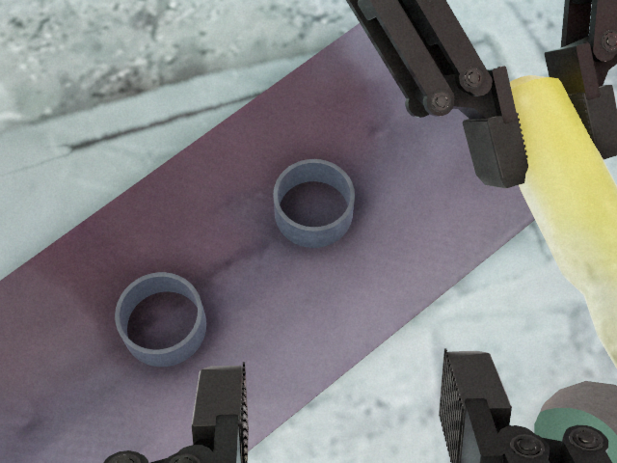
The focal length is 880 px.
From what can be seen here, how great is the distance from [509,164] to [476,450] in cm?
9.8

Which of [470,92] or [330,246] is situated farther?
[330,246]

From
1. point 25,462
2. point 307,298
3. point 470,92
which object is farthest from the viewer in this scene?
point 307,298

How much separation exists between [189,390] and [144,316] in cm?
3.2

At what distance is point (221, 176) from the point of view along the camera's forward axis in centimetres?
33.6

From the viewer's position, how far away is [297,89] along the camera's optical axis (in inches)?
13.83

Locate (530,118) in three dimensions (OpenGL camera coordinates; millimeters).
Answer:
(58, 29, -227)

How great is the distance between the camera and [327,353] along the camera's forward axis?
30.7 centimetres

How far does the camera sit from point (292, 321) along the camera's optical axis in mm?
312

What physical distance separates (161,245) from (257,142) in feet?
0.183

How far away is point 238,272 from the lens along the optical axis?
32.0 centimetres

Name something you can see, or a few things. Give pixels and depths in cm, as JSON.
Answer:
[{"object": "yellow screwdriver", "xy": [611, 292], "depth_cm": 21.0}, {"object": "dark ring", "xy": [129, 293], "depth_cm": 30.2}]

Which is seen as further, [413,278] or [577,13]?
[413,278]

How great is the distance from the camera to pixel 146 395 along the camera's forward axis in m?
0.300

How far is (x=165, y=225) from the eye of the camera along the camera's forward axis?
32.7 centimetres

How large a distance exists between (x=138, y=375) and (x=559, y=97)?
168mm

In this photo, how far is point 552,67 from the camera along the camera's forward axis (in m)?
0.239

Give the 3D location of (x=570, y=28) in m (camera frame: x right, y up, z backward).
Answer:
(0.072, 0.055, -0.239)
